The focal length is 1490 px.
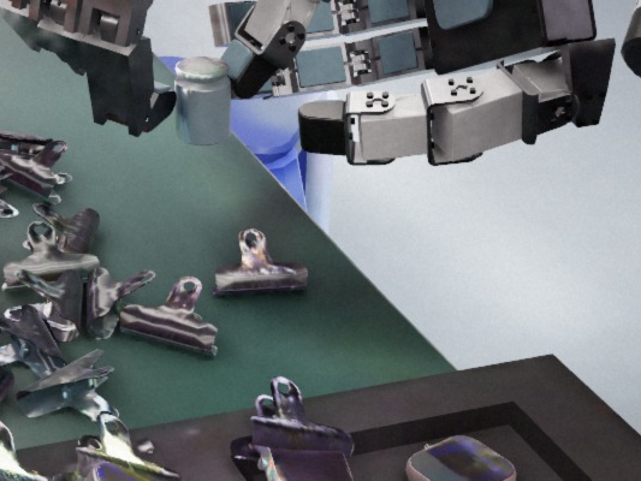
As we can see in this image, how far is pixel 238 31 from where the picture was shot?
2.699ft

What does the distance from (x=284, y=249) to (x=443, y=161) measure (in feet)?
0.48

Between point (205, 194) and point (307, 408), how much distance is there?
0.29 m

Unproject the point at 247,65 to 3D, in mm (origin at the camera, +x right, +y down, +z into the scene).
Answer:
(-40, -94, 803)

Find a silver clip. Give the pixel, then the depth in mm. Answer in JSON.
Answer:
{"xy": [84, 376], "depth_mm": 723}

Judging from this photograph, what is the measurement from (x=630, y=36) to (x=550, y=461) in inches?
8.38

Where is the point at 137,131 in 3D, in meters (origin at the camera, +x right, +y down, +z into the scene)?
(-0.094, -0.056, 0.766)

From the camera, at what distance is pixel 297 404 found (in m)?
0.67

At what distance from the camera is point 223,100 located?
80.1 centimetres

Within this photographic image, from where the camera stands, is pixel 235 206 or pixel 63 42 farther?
pixel 235 206

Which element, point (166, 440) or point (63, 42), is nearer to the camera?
point (166, 440)

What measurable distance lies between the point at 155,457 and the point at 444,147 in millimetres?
245

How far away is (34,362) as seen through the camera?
0.76 metres

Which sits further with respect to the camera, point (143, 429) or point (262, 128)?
point (262, 128)

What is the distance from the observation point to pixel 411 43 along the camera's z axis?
2.950 feet

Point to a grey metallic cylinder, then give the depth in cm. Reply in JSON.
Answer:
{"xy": [201, 96], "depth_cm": 79.4}

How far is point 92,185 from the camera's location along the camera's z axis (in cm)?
95.6

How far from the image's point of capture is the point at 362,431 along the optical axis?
691 millimetres

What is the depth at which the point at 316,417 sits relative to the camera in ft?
2.28
